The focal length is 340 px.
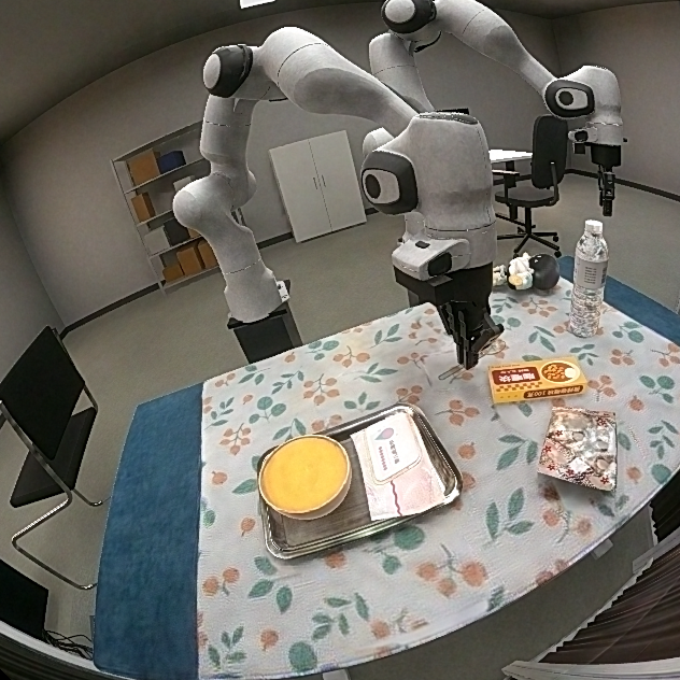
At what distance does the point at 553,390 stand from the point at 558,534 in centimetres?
21.9

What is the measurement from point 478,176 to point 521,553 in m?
0.406

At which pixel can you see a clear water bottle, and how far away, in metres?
(591, 267), 0.431 metres

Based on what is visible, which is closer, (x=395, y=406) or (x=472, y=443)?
(x=472, y=443)

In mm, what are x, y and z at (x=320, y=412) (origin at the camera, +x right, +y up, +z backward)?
(-33, -119, -546)

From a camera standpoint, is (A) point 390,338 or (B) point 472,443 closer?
(B) point 472,443

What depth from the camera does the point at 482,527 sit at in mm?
320

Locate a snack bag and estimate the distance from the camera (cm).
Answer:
(592,464), 29.8 cm

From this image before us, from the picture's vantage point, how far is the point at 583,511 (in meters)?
0.285

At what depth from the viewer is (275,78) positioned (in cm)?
41.4

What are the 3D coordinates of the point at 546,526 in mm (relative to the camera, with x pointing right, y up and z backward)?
(229, -214, -291)

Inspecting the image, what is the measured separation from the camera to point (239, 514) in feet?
1.355

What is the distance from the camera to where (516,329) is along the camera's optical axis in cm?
58.3

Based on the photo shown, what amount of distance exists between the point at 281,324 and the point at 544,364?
25.16 inches

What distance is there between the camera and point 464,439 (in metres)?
0.430

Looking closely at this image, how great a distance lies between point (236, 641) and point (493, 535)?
314 millimetres

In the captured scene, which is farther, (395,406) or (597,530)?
(395,406)

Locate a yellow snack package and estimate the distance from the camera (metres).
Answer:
(570, 382), 0.416 metres

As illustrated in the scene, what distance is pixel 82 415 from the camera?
3.758 feet

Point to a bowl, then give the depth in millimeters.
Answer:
(308, 463), 409 millimeters

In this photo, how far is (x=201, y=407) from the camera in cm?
63.4
